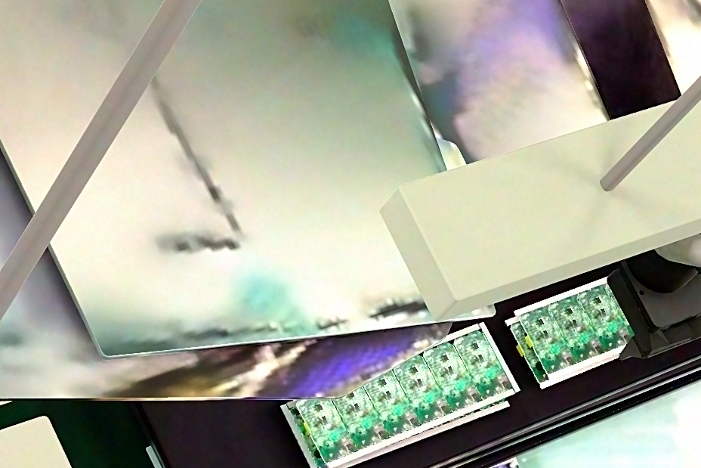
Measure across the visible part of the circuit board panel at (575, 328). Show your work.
Actual size ≈ 6.4 cm
Edge pixels: (562, 293), (590, 364)
Size in pixels = sqrt((590 - 562)^2 + (364 - 293)^2) = 76 px
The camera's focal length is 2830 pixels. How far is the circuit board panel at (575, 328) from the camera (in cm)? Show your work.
Depth = focal length * actual size / size in pixels = 2830 * 6.4 / 76 = 238.3 cm
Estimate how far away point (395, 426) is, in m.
2.19
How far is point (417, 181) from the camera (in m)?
1.49
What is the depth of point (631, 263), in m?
2.20
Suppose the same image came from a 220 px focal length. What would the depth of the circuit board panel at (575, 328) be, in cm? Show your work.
Depth = focal length * actual size / size in pixels = 220 * 6.4 / 76 = 18.5 cm
